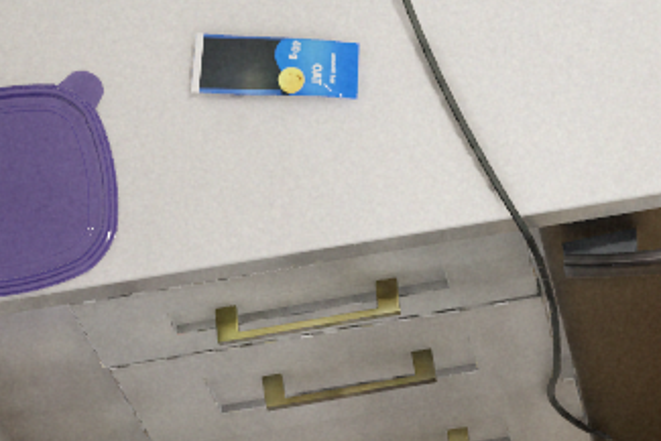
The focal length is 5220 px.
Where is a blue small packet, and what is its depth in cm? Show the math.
Pixel: (265, 59)
Edge pixels: (193, 62), (357, 70)
Size in pixels = √((357 − 193)² + (70 − 62)²) = 164 px
Physical size ≈ 13.2 cm
Depth = focal length × physical size ÷ size in pixels = 5220 × 13.2 ÷ 164 = 420.1 cm
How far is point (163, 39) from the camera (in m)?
4.193
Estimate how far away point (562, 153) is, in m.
4.146
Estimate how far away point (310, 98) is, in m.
4.172
